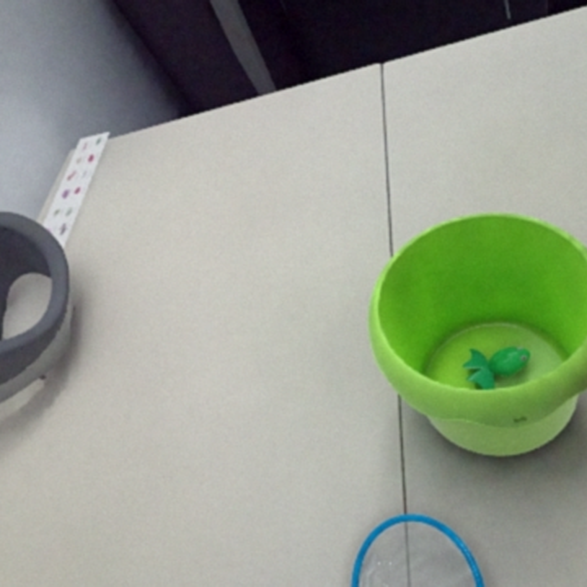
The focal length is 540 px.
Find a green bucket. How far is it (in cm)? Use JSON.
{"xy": [566, 295], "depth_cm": 29.1}
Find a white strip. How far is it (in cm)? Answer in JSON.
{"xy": [66, 207], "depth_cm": 61.2}
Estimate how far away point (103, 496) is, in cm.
37.6
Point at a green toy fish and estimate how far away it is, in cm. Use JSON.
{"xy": [509, 366], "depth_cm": 32.1}
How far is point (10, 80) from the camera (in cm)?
63.5
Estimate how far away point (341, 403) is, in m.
0.36
